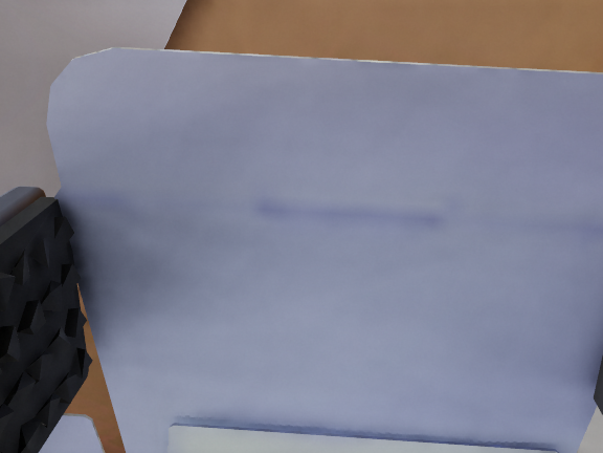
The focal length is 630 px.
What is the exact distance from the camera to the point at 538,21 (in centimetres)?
13.5

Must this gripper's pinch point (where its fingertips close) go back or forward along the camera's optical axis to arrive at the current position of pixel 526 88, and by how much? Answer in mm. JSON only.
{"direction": "back", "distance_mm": 17}

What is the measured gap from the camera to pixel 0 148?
0.157 meters

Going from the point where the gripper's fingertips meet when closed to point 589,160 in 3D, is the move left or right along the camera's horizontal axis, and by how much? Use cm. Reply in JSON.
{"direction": "right", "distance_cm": 2.1}

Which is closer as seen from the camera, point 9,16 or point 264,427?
point 264,427

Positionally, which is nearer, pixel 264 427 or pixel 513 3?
pixel 264 427

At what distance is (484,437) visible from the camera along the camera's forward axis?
0.082 metres

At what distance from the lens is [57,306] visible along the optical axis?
65 mm

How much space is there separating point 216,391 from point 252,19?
0.288ft

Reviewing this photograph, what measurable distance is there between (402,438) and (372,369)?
13mm

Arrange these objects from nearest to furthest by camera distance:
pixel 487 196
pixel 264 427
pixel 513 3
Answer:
pixel 487 196, pixel 264 427, pixel 513 3

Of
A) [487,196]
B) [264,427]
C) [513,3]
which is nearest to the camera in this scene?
[487,196]

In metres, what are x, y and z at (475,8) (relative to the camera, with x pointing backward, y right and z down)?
(-0.135, 0.038, -0.047)

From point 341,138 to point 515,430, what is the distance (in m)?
0.048

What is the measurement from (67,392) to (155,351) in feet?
0.042

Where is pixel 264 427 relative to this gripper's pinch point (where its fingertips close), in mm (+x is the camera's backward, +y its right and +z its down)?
(-16, -11, 19)

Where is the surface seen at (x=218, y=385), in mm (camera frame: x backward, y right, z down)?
(-81, -11, 20)

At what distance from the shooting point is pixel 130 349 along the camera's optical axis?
79mm

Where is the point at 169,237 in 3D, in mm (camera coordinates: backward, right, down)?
(-68, -14, 1)

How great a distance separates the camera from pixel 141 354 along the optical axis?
0.260 feet

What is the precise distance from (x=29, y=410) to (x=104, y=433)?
177mm

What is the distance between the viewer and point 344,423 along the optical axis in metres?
0.083

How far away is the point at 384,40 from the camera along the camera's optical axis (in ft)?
0.458

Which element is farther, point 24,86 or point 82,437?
point 24,86

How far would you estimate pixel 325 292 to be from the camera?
7.0 cm

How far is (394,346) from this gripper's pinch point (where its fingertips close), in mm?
9
